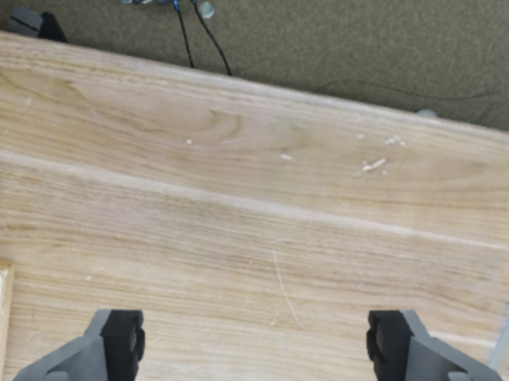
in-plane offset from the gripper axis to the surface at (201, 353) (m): left 0.054 / down 0.229
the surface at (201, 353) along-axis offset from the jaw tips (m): 0.274
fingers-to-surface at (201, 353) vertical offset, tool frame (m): down 0.229
